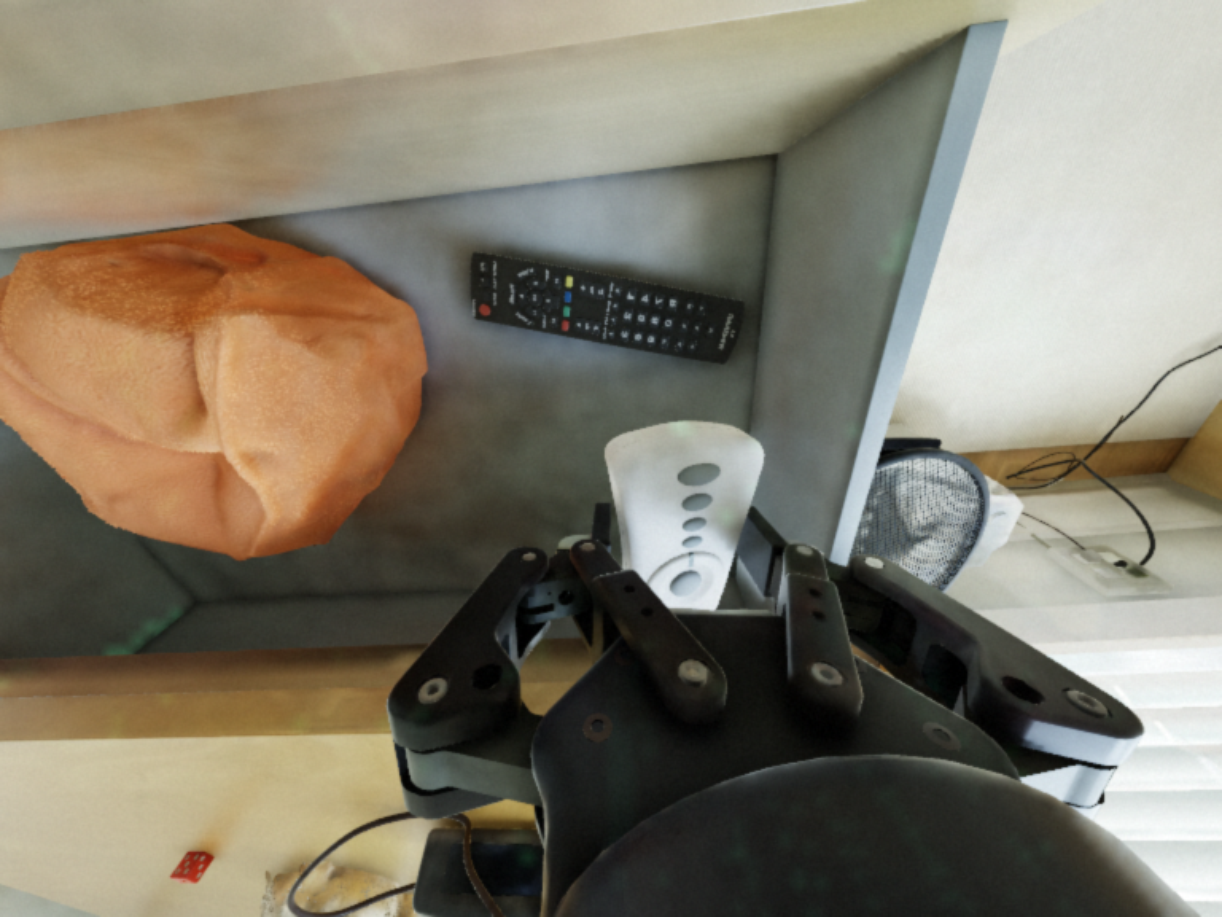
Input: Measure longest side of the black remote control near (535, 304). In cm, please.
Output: 21.0 centimetres.
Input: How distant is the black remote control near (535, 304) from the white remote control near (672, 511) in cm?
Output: 21.3 centimetres.
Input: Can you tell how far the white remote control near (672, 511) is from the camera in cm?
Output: 13.6 centimetres.
